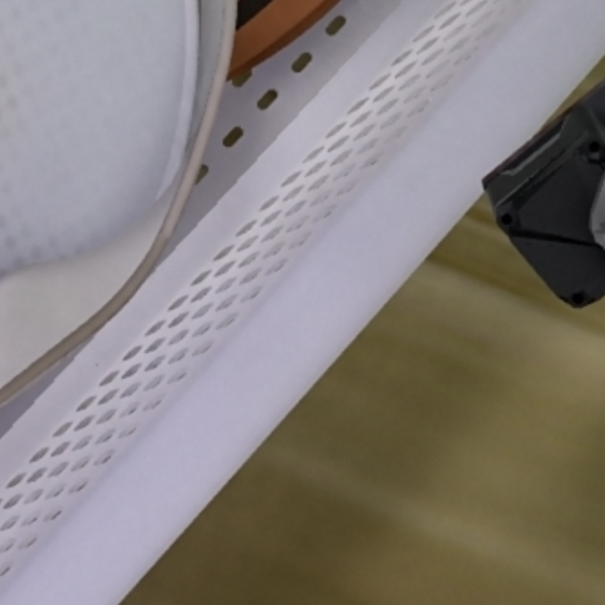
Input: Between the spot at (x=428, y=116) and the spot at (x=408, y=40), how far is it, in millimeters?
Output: approx. 97 mm
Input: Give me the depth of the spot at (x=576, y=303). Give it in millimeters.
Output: approx. 816 mm
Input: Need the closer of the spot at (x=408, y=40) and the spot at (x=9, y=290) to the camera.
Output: the spot at (x=9, y=290)
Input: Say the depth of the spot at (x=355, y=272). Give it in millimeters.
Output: approx. 877 mm
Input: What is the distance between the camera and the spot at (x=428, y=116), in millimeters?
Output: approx. 891 mm
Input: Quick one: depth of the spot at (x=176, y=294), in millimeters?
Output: approx. 964 mm
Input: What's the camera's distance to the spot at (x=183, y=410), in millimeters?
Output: approx. 865 mm
